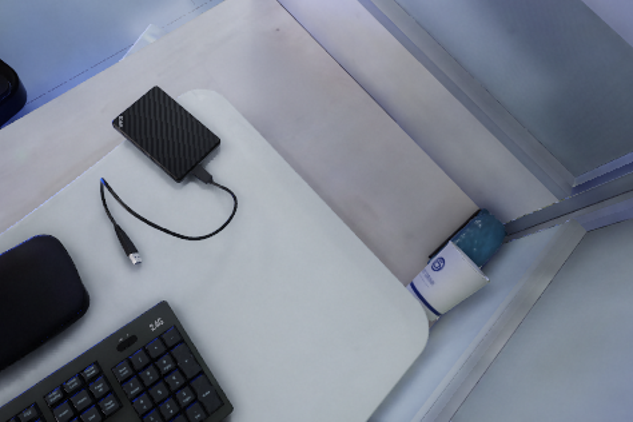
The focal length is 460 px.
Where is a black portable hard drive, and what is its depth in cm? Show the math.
Location: (160, 132)
Endpoints: (133, 104), (200, 162)
Apparent size = √((200 - 133)² + (162 - 104)²) = 89 px
True size ≈ 11.7 cm
Distance = focal length × true size / apparent size = 460 × 11.7 / 89 = 60.5 cm
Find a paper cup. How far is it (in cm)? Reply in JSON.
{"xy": [441, 275], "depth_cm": 59.6}
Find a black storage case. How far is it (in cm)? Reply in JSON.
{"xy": [40, 282], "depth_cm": 48.3}
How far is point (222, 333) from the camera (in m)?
0.531
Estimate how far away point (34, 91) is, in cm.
142.7
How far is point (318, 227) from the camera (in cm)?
60.1
